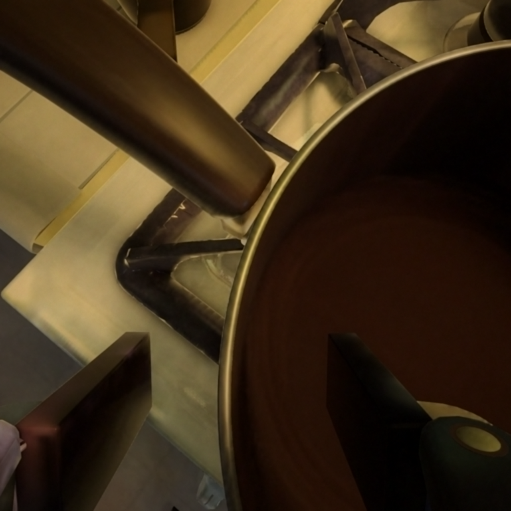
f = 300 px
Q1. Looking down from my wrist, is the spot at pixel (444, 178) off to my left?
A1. no

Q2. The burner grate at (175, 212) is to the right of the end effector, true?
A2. no

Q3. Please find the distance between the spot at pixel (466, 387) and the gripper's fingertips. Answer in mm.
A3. The gap is 122 millimetres.

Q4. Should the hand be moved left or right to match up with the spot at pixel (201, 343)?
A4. Going by the photo, left.

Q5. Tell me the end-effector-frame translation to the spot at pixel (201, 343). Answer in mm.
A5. Go 26 millimetres left, 26 millimetres down and 78 millimetres forward.

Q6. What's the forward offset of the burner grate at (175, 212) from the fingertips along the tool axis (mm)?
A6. 105 millimetres.

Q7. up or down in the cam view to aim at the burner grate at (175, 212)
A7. Up, in the camera frame.

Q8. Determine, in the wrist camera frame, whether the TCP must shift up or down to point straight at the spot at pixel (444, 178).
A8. Should be up.

